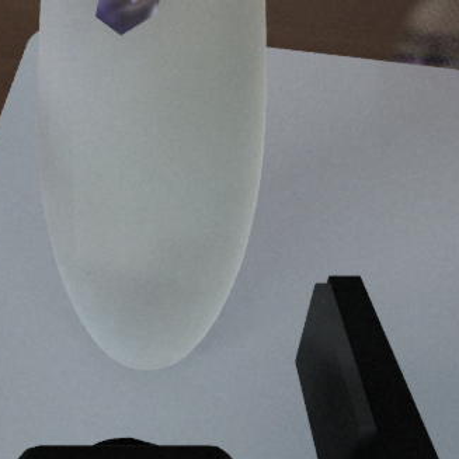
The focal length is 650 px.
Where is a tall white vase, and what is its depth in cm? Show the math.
Pixel: (167, 251)
Endpoints: (40, 185), (259, 185)
Span in the image = 259 − 40 = 219 px
Actual span ≈ 6.6 cm
Distance = focal length × actual span / span in the image = 650 × 6.6 / 219 = 19.6 cm
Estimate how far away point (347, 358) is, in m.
0.121
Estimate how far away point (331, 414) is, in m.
0.125
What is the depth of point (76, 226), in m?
0.194
